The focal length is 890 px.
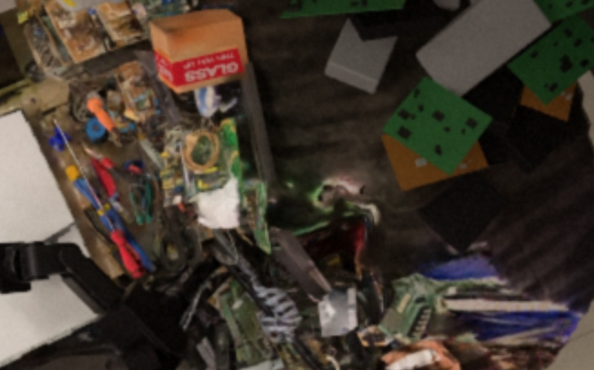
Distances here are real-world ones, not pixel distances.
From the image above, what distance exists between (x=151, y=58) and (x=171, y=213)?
34.9 cm

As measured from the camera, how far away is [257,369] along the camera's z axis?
2.219 meters

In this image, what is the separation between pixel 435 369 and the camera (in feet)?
7.048

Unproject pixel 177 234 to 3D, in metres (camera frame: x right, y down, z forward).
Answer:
(-0.271, 0.113, 2.000)

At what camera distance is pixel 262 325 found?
6.568ft

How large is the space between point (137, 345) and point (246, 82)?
1.965 ft

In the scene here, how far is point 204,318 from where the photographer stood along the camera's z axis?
7.664ft

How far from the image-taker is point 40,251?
1.695m

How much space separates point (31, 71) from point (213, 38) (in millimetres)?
487

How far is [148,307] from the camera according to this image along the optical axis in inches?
69.26

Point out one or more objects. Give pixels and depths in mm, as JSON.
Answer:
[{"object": "cardboard box", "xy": [213, 46], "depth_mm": 1841}]

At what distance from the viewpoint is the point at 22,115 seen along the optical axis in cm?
199.8

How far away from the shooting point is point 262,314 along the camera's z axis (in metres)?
2.046

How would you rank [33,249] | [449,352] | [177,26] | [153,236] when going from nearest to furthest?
1. [33,249]
2. [177,26]
3. [153,236]
4. [449,352]

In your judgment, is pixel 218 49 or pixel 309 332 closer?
pixel 218 49

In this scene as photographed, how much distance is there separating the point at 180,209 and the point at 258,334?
37.0 cm

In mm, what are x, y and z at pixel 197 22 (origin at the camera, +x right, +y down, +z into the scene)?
(-207, -336, 1832)

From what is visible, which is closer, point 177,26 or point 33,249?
point 33,249
